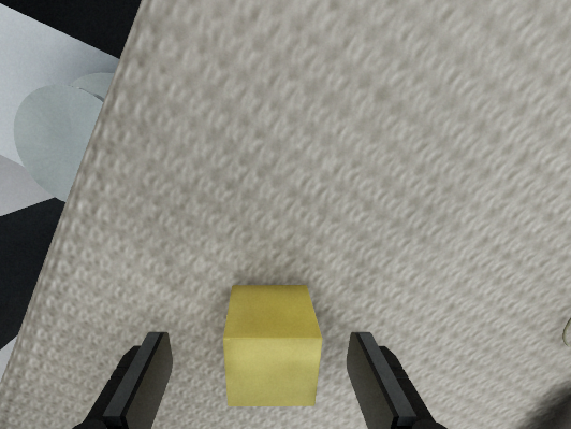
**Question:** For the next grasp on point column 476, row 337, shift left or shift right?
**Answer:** right

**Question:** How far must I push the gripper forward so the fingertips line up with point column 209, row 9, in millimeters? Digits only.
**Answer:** 20

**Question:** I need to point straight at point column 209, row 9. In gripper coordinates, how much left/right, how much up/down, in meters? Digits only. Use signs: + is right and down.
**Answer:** (-0.016, -0.122)

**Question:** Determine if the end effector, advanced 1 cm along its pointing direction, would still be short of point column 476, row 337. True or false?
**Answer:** True

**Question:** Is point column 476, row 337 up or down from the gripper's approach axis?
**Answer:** down

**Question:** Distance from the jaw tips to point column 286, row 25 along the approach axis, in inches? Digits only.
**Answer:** 0.8

